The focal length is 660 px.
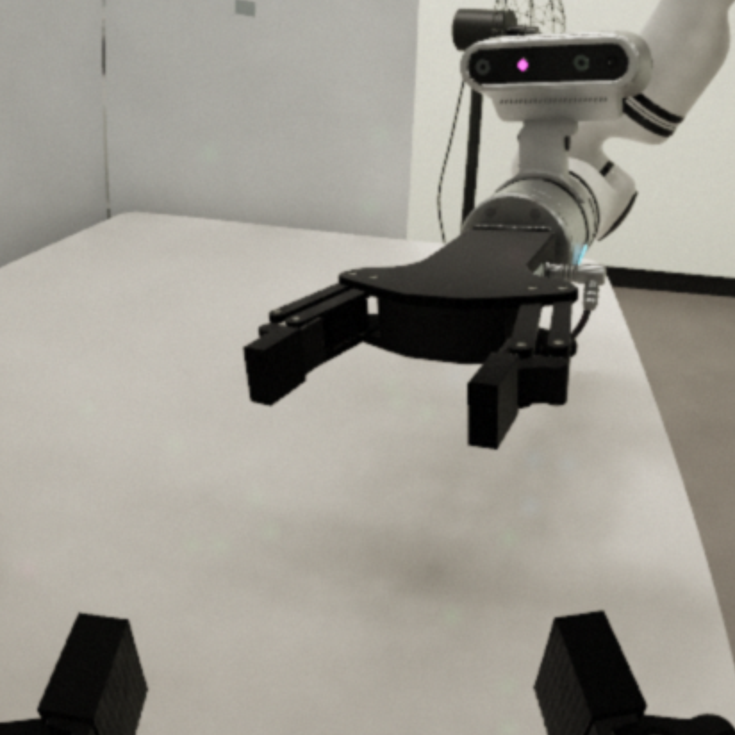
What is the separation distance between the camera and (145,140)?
0.762 meters

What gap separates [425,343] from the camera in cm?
22.5

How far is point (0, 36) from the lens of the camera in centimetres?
54.7

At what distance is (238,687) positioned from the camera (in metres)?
0.228

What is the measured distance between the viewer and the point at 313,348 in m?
0.215

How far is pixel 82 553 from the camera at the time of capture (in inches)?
11.01

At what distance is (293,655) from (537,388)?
0.486 feet

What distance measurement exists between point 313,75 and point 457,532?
568 mm

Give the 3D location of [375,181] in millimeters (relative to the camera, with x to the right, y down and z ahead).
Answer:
(10, -215, 740)

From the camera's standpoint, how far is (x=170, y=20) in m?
0.687

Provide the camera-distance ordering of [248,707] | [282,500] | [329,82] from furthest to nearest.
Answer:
[329,82] → [282,500] → [248,707]

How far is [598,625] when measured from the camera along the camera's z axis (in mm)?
90

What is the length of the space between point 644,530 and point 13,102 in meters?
0.694

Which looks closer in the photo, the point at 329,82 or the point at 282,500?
the point at 282,500

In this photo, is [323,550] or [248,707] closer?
[248,707]

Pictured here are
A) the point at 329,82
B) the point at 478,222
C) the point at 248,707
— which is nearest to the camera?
the point at 248,707

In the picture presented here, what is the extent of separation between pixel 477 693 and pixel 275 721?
0.243 ft

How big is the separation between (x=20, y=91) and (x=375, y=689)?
67.0 cm

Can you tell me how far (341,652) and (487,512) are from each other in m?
0.114

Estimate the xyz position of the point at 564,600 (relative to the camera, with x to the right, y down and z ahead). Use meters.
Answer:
(0.086, 0.106, 0.275)

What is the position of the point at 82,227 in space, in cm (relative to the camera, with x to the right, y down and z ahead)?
(-36.2, -16.7, 77.0)

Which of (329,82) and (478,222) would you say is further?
(329,82)

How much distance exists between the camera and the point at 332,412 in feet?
1.350
